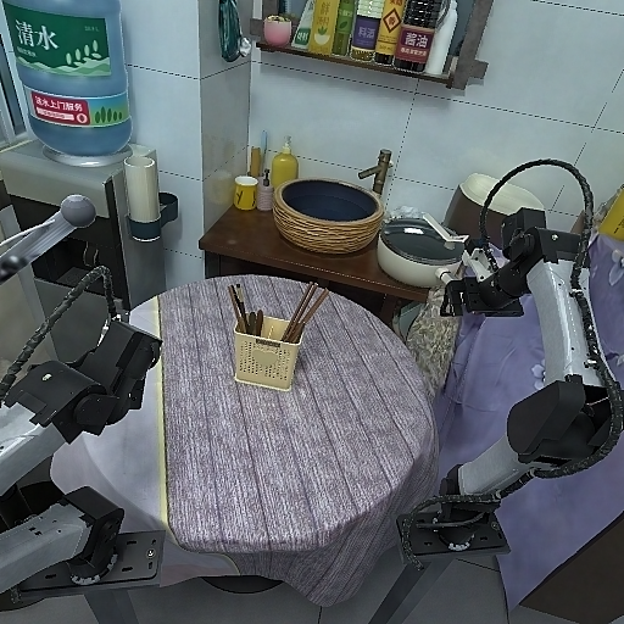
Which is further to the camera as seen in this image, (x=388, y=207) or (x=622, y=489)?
(x=388, y=207)

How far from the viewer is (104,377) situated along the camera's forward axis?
0.526 m

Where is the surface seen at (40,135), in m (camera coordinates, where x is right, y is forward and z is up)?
(-0.746, 1.193, 0.484)

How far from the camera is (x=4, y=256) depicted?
53.4 cm

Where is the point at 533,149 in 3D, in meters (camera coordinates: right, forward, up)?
(0.791, 1.552, 0.582)

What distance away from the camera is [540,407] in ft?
1.673

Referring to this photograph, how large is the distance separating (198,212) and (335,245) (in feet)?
1.652

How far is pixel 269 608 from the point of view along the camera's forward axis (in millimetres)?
1344

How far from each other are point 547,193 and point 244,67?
120.7cm

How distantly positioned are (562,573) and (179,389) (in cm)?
123.1

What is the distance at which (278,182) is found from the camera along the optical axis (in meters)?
1.735

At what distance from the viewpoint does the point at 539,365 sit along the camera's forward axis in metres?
1.431

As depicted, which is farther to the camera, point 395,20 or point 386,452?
point 395,20

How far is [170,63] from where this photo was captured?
125.9 centimetres

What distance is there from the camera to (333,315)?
128.0 cm

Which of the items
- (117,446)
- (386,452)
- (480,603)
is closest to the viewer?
(117,446)

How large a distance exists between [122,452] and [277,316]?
54.2cm
